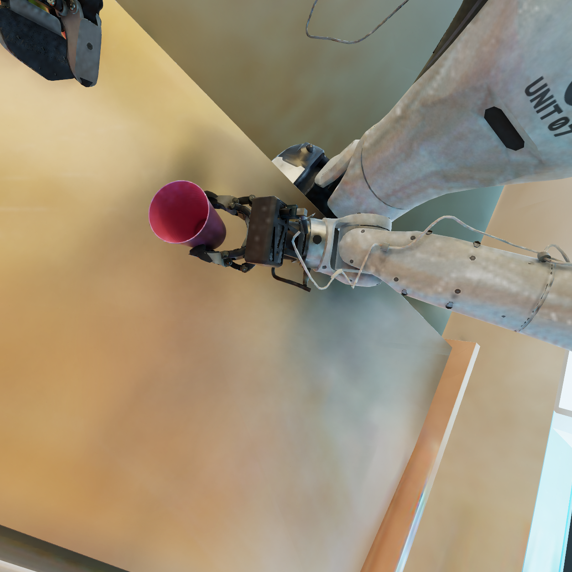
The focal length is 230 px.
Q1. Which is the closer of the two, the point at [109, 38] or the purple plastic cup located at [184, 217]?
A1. the purple plastic cup located at [184, 217]

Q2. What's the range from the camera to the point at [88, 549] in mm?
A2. around 427 millimetres

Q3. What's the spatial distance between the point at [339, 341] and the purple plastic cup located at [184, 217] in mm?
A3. around 533 millimetres

